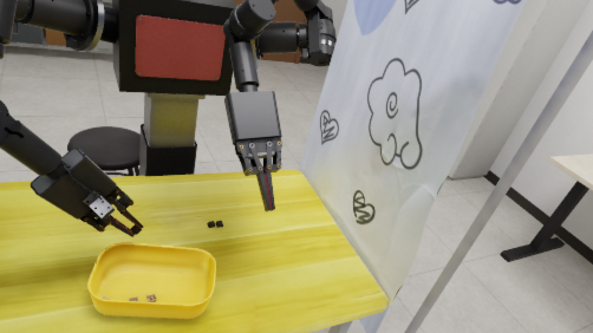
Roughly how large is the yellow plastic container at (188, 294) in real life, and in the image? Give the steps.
Actual span ≈ 24.7 cm
Edges: (90, 277), (214, 283)
Span in pixels = √((214 − 90)² + (283 − 277)²) = 124 px
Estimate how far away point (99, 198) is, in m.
0.737
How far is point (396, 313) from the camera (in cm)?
198.5
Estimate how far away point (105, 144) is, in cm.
172.6
